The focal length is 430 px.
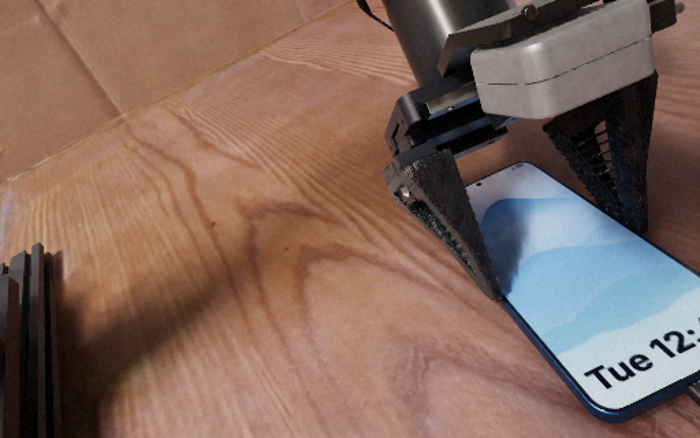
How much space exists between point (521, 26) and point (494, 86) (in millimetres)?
22

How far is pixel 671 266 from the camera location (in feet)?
0.62

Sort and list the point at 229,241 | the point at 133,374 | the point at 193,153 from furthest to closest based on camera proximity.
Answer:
1. the point at 193,153
2. the point at 229,241
3. the point at 133,374

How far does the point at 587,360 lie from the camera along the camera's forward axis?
17.1 centimetres

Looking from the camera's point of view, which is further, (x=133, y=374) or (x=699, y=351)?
(x=133, y=374)

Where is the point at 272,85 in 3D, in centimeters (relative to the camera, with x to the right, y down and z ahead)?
(-11.1, -19.1, 62.0)

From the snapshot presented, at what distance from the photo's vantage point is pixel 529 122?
333 millimetres

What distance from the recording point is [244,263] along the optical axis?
1.022 feet

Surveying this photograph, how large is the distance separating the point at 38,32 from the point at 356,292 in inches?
26.85

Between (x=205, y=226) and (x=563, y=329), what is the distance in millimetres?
287

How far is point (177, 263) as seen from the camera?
1.116 ft

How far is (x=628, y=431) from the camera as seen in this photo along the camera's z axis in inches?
6.17

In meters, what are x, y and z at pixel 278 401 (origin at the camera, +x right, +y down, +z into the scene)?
(-0.036, 0.090, 0.214)

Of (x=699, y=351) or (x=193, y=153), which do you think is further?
(x=193, y=153)

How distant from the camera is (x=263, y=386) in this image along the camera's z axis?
0.22 meters

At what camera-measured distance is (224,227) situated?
1.176 feet

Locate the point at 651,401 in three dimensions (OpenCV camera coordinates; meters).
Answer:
(0.107, 0.065, 0.153)

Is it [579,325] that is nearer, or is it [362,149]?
[579,325]

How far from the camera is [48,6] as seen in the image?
0.64m

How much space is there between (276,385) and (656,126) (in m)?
0.28

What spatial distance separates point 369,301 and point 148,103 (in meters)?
0.66

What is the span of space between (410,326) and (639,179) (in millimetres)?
128

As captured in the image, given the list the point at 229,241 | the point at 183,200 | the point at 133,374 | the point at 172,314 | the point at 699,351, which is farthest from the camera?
the point at 183,200
